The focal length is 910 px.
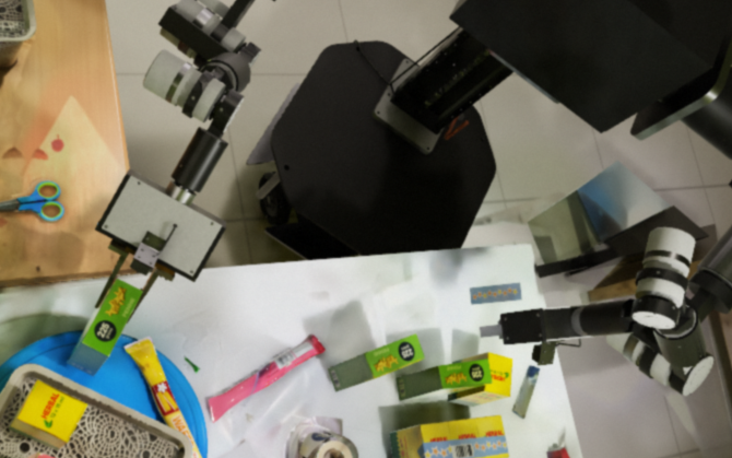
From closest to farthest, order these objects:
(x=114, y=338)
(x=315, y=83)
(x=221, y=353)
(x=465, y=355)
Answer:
(x=114, y=338) → (x=221, y=353) → (x=465, y=355) → (x=315, y=83)

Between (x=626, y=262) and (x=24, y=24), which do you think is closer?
(x=24, y=24)

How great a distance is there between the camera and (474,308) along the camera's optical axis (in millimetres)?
1619

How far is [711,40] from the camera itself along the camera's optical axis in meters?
1.36

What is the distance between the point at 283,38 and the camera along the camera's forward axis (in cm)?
250.1

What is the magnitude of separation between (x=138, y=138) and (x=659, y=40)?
1335 millimetres

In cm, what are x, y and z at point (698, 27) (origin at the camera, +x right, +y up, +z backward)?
(48.8, 29.5, -135.3)

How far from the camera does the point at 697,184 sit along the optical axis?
3.01 metres

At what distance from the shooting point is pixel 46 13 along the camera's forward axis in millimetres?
1419

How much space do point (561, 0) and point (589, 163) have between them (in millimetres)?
1542

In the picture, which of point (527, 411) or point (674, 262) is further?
point (527, 411)

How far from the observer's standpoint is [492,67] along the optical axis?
196.2 centimetres

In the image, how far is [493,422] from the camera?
1434 mm

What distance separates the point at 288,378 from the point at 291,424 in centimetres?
7.1

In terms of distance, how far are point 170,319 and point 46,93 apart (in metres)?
0.39

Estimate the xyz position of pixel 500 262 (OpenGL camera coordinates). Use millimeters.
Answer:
(247, -62, -1672)

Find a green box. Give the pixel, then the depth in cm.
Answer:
(436,384), 139.2 cm

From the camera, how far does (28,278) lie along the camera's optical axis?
1.29 meters

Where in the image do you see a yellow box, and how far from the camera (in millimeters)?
(47, 413), 1010 millimeters

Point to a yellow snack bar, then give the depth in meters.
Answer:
[145,351], 1.278 meters
